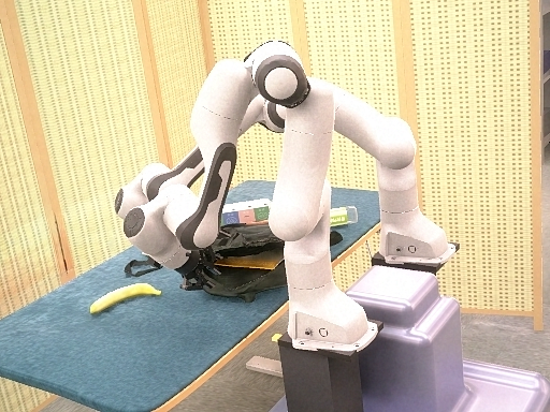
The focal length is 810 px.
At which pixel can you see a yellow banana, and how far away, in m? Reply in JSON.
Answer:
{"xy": [117, 298], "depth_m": 2.288}

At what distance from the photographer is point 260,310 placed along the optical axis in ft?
7.058

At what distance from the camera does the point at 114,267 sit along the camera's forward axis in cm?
254.8

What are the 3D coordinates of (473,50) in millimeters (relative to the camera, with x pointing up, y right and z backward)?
(568, 726, -2952)

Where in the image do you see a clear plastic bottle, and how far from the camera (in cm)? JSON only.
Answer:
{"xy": [339, 220], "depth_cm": 262.2}

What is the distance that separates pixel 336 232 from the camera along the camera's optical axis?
2542 mm

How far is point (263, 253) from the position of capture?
8.085 ft

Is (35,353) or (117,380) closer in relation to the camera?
(117,380)

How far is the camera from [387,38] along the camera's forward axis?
305.8 cm

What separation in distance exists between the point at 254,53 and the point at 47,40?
4.460 ft

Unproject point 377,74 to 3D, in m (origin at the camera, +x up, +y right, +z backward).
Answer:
(0.512, 0.400, -3.139)

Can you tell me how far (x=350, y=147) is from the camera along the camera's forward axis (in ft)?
10.948

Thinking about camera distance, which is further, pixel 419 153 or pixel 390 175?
pixel 419 153

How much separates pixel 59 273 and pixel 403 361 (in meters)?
1.538

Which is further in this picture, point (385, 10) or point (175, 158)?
point (175, 158)

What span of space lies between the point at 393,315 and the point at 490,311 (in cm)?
139.3

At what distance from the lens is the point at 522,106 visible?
2967mm

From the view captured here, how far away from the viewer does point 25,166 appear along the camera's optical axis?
2.897 m

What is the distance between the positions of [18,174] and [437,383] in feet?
5.427
